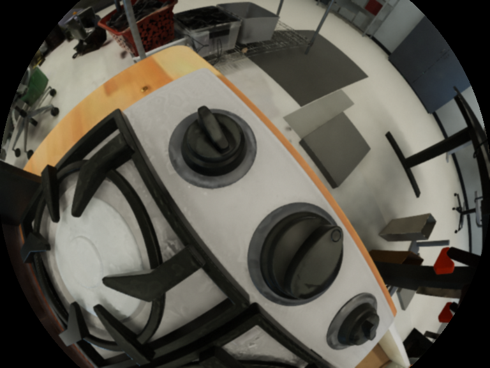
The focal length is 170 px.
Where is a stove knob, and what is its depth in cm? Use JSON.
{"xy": [214, 135], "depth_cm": 7.3}
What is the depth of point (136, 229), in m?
0.08
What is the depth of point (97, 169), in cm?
6.1
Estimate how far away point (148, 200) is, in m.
0.08
